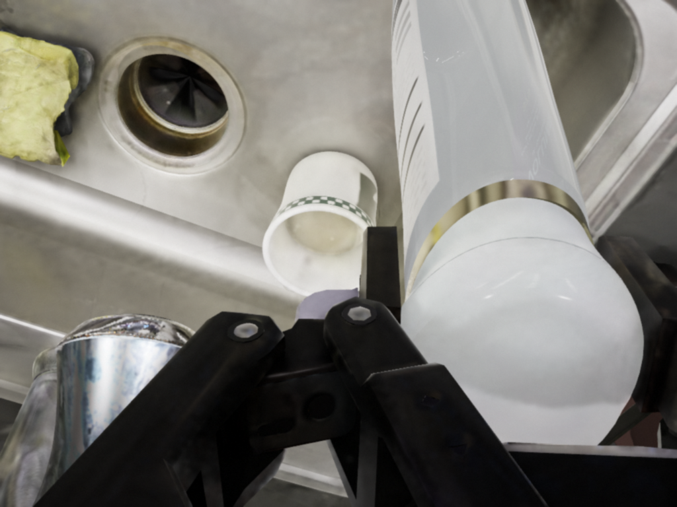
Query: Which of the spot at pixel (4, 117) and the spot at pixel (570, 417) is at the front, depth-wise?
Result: spot at pixel (570, 417)
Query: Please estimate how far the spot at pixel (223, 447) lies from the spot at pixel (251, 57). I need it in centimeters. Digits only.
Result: 43.3
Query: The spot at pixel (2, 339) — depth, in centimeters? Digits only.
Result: 53.0
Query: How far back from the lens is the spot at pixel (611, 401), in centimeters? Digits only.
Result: 13.7
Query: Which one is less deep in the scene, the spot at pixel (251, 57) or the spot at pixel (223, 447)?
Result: spot at pixel (223, 447)
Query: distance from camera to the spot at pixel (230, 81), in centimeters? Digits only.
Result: 53.3
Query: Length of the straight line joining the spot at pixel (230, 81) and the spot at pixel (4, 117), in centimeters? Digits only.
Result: 17.0
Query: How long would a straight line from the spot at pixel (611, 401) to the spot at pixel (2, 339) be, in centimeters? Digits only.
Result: 49.6
